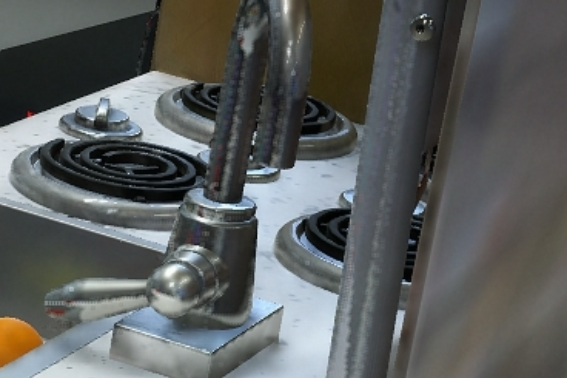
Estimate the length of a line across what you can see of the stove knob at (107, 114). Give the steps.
Real span: about 3.5 cm
Edge pixels: (74, 114), (127, 114)
Span in the image = 127 - 74 = 53 px
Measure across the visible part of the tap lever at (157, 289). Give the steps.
Real span: about 7.7 cm
Edge pixels: (55, 317), (214, 274)
Span in the image = sqrt((214 - 55)^2 + (317 - 274)^2) = 165 px
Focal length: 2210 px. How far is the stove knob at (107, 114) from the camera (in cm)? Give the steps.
Distance from the camera = focal length * real span / span in the image = 2210 * 3.5 / 53 = 145.9 cm
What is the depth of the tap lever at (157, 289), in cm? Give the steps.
Distance from the camera = focal length * real span / span in the image = 2210 * 7.7 / 165 = 103.1 cm
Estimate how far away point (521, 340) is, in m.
1.042
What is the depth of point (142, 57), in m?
1.621
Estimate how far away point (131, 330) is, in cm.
102.6
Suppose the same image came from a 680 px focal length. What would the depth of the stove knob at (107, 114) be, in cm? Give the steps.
Distance from the camera = focal length * real span / span in the image = 680 * 3.5 / 53 = 44.9 cm
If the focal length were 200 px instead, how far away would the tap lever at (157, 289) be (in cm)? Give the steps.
Distance from the camera = focal length * real span / span in the image = 200 * 7.7 / 165 = 9.3 cm
